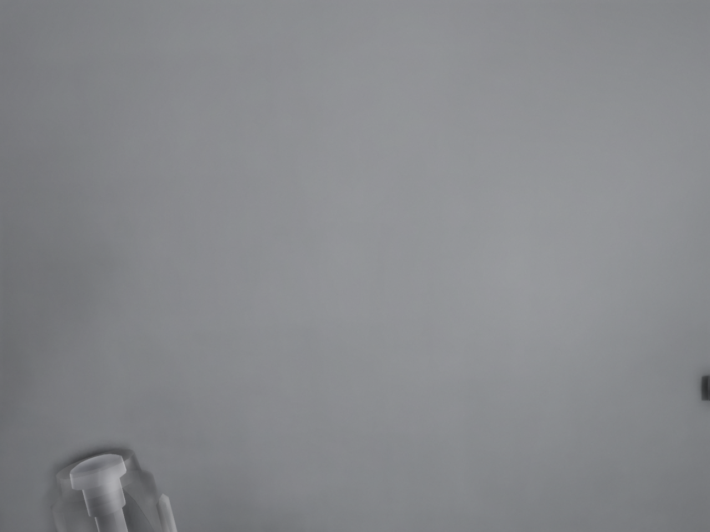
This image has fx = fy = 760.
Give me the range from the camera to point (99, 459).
Approximately 12.4 centimeters.

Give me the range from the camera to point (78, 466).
Approximately 12.3 centimeters.

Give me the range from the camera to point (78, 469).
Approximately 12.2 centimeters.

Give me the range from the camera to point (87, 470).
Approximately 12.1 centimeters.

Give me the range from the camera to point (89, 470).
Approximately 12.0 centimeters.

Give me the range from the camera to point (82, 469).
Approximately 12.1 centimeters.

